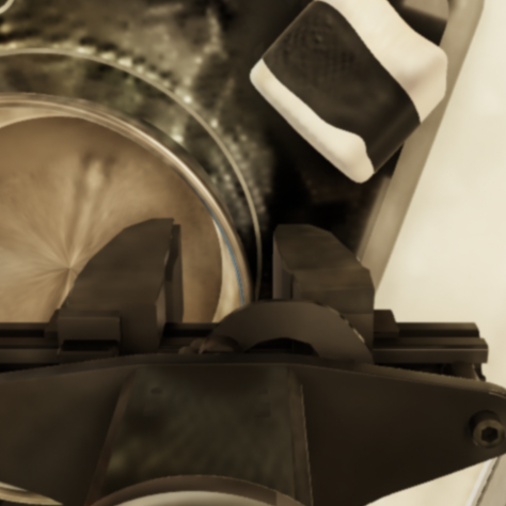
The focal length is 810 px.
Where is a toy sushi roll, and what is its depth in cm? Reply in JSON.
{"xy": [349, 58], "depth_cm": 16.2}
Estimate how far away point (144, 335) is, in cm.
14.7
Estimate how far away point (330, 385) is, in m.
0.13
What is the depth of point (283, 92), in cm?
16.2
